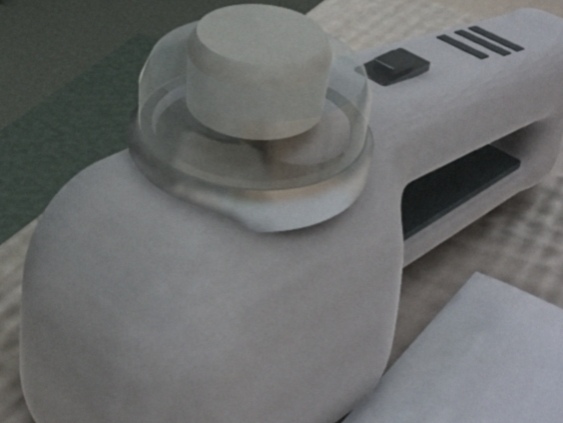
Looking through the camera, point (112, 274) is about twenty-five centimetres away.
Looking through the camera, point (235, 19) is about twenty-six centimetres away.
From where the picture was taken, the white handheld steamer at (148, 360) is about twenty-five centimetres away.
The distance between the lens and point (303, 49) is twenty-five centimetres.
